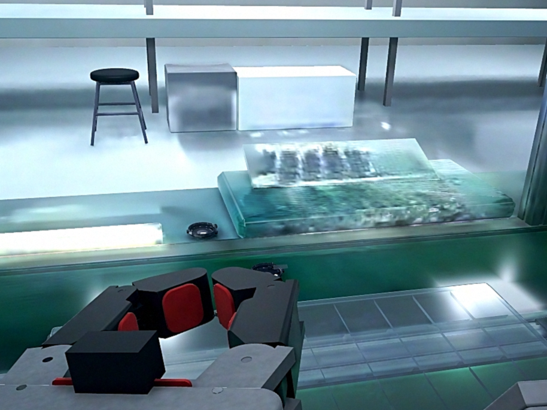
depth at the round black dish at (206, 231):
94 centimeters.
further back: the spot at pixel (447, 258) or the spot at pixel (225, 191):
The spot at pixel (225, 191).
the spot at pixel (119, 406) distance from the round black dish at (206, 231):
67 centimeters.
the spot at pixel (9, 218) or the spot at pixel (89, 359) in front:
The spot at pixel (89, 359).
